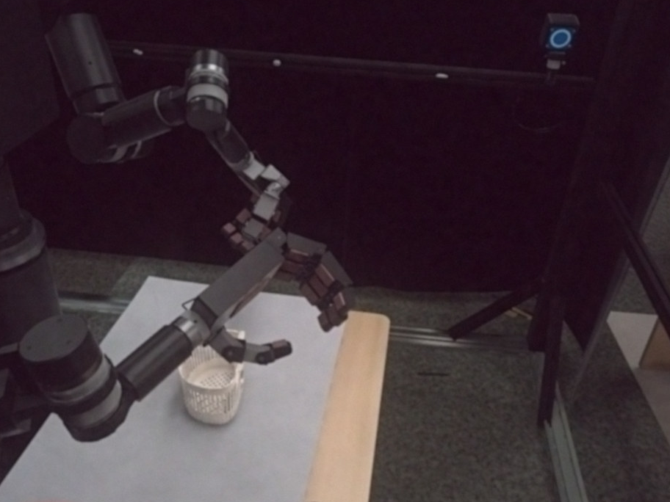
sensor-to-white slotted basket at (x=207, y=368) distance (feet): 4
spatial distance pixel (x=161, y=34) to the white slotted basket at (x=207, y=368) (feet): 4
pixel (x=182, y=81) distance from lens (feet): 7
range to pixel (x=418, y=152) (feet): 7
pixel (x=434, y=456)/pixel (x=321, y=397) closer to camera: pixel (x=321, y=397)
